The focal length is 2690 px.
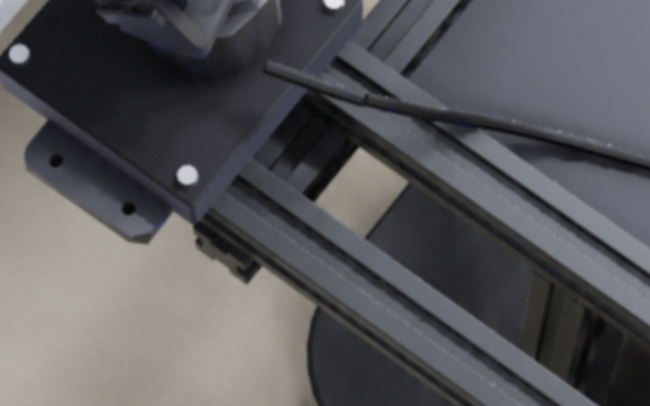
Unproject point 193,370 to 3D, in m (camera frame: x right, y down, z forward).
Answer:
(-0.095, 0.122, 1.956)

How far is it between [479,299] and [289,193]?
0.62 metres

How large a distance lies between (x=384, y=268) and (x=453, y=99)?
98mm

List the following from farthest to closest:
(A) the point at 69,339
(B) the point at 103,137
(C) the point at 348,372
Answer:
1. (A) the point at 69,339
2. (C) the point at 348,372
3. (B) the point at 103,137

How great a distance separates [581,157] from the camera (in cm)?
121.8

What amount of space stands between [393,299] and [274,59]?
11.8 cm

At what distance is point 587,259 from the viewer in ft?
3.86

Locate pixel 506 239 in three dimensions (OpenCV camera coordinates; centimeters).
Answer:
(8.1, 1.6, 120.0)

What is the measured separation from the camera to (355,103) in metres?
1.15

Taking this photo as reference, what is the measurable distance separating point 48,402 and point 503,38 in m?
0.80

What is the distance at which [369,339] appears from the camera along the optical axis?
1188mm

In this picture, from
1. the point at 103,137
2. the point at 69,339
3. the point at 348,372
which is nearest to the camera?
the point at 103,137

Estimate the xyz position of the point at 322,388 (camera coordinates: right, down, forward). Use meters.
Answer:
(-0.001, 0.122, 1.774)

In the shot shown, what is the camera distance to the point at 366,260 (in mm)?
1177

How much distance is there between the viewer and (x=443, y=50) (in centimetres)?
123.7

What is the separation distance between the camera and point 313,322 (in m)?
1.79

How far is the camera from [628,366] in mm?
1516

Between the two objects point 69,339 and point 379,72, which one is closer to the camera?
point 379,72

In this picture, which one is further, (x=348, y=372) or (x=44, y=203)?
(x=44, y=203)

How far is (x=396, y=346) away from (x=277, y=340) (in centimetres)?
79.8

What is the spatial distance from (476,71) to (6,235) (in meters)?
0.83

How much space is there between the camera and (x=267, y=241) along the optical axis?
1180 mm

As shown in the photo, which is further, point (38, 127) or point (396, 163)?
point (38, 127)
